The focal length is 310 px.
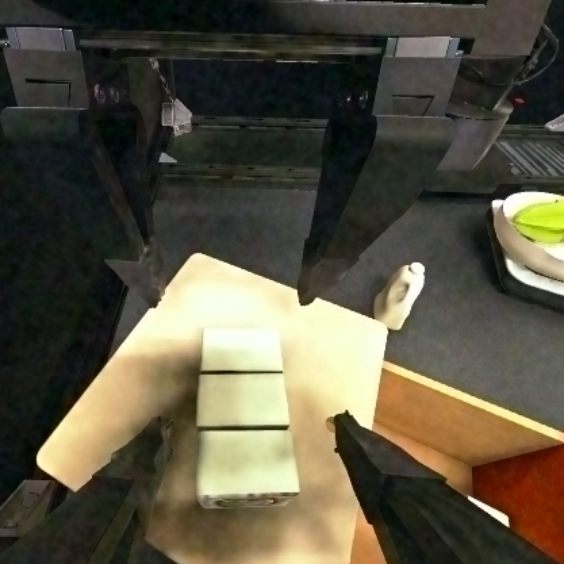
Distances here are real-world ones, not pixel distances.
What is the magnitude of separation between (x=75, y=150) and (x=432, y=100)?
95 mm

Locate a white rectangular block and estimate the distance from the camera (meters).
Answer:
[268, 406], 0.129 meters

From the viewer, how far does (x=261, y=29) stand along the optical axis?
0.235ft

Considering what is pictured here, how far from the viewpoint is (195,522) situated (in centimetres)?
13.1

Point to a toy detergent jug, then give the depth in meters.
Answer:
[390, 307], 0.318 meters

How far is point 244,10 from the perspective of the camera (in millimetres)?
69

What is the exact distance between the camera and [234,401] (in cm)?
12.8

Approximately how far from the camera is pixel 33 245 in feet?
0.612

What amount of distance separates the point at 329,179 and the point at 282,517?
0.466 feet

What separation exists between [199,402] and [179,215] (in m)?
0.329

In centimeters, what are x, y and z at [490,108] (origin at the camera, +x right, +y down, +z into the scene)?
(25.2, -22.4, 43.2)

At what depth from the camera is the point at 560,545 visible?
0.598 feet

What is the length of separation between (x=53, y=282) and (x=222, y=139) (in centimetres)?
42.6

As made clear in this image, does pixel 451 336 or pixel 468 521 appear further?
pixel 451 336

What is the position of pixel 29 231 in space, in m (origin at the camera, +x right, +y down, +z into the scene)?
(-0.175, -0.035, 0.182)

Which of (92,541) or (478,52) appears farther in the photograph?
(478,52)

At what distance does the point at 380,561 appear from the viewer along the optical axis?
0.216 m

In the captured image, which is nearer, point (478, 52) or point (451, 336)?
point (478, 52)

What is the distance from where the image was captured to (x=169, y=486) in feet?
0.448
